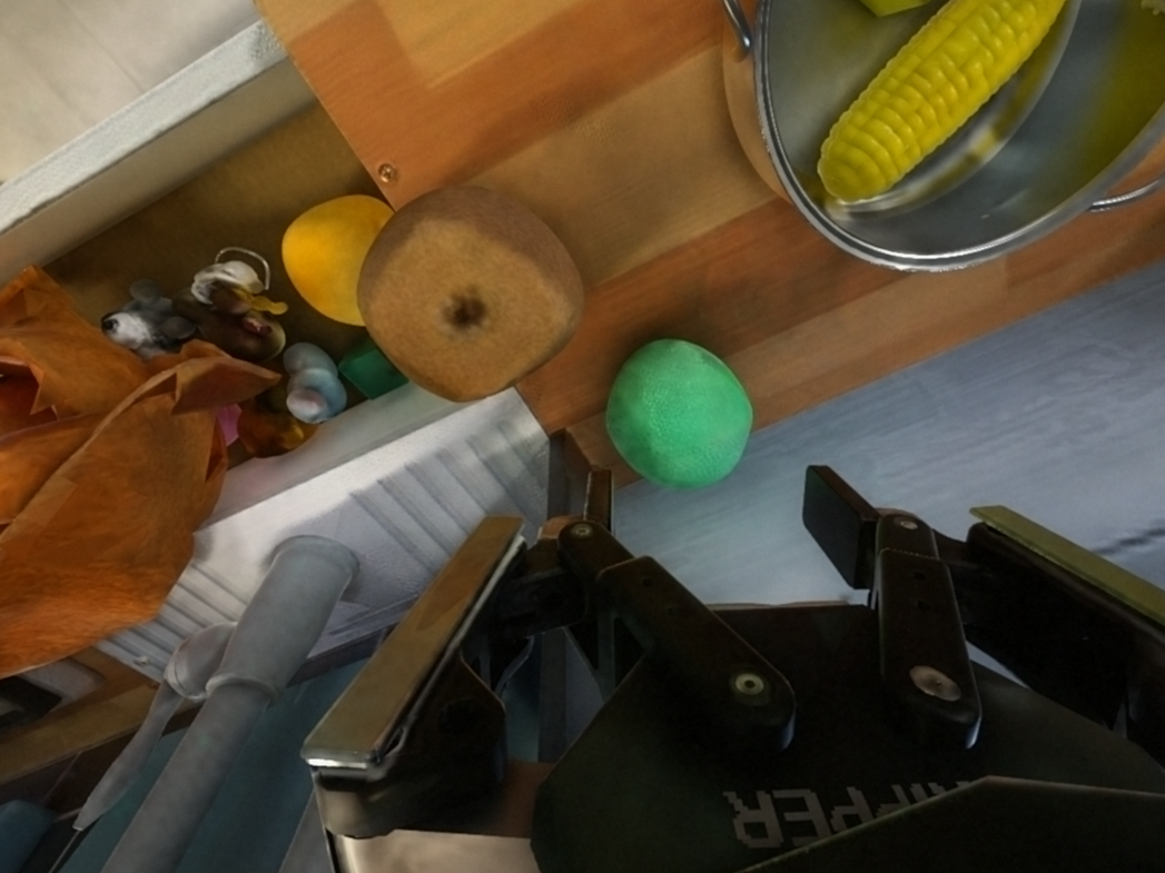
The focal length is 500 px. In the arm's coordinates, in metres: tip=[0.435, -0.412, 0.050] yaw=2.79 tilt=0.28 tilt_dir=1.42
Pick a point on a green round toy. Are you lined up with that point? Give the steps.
Green round toy: pixel (689, 412)
Going straight down, the gripper lands at: (689, 436)
Error right in the picture: about 0.001 m
Error up in the picture: about 0.008 m
Picture right, in the arm's axes = (cos(yaw), sin(yaw)) = (cos(2.79), sin(2.79)) = (-0.939, 0.344)
Picture up, in the arm's axes = (-sin(yaw), cos(yaw)) = (-0.344, -0.939)
Move = error right * picture right + error up * picture up = 0.001 * (-0.939, 0.344) + 0.008 * (-0.344, -0.939) = (-0.004, -0.007) m
New position = tip + move = (0.435, -0.412) + (-0.004, -0.007) = (0.431, -0.419) m
Length of the move = sqrt((-0.004)^2 + (-0.007)^2) = 0.008 m
Lined up (within 0.02 m)? 0.008 < 0.02, so yes
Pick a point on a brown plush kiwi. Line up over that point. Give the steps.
Brown plush kiwi: pixel (491, 324)
Going straight down, the gripper lands at: (689, 436)
Error right in the picture: about -0.070 m
Error up in the picture: about 0.049 m
Picture right, in the arm's axes = (cos(yaw), sin(yaw)) = (cos(2.79), sin(2.79)) = (-0.939, 0.344)
Picture up, in the arm's axes = (-sin(yaw), cos(yaw)) = (-0.344, -0.939)
Move = error right * picture right + error up * picture up = -0.070 * (-0.939, 0.344) + 0.049 * (-0.344, -0.939) = (0.049, -0.070) m
New position = tip + move = (0.435, -0.412) + (0.049, -0.070) = (0.484, -0.482) m
Length of the move = sqrt(0.049^2 + (-0.070)^2) = 0.085 m
Lined up before the move (within 0.02 m)? 0.085 >= 0.02, so no
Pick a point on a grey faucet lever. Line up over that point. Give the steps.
Grey faucet lever: pixel (195, 653)
Going straight down, the gripper lands at: (689, 436)
Error right in the picture: about -0.234 m
Error up in the picture: about -0.119 m
Picture right, in the arm's axes = (cos(yaw), sin(yaw)) = (cos(2.79), sin(2.79)) = (-0.939, 0.344)
Picture up, in the arm's axes = (-sin(yaw), cos(yaw)) = (-0.344, -0.939)
Move = error right * picture right + error up * picture up = -0.234 * (-0.939, 0.344) + (-0.119) * (-0.344, -0.939) = (0.261, 0.031) m
New position = tip + move = (0.435, -0.412) + (0.261, 0.031) = (0.696, -0.381) m
Length of the move = sqrt(0.261^2 + 0.031^2) = 0.263 m
Lined up before the move (within 0.02 m)? 0.263 >= 0.02, so no
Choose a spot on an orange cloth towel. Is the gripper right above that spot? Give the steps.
Orange cloth towel: pixel (36, 482)
Going straight down, the gripper lands at: (689, 436)
Error right in the picture: about -0.279 m
Error up in the picture: about -0.031 m
Picture right, in the arm's axes = (cos(yaw), sin(yaw)) = (cos(2.79), sin(2.79)) = (-0.939, 0.344)
Picture up, in the arm's axes = (-sin(yaw), cos(yaw)) = (-0.344, -0.939)
Move = error right * picture right + error up * picture up = -0.279 * (-0.939, 0.344) + (-0.031) * (-0.344, -0.939) = (0.273, -0.067) m
New position = tip + move = (0.435, -0.412) + (0.273, -0.067) = (0.708, -0.479) m
Length of the move = sqrt(0.273^2 + (-0.067)^2) = 0.281 m
Lined up (within 0.02 m)? 0.281 >= 0.02, so no
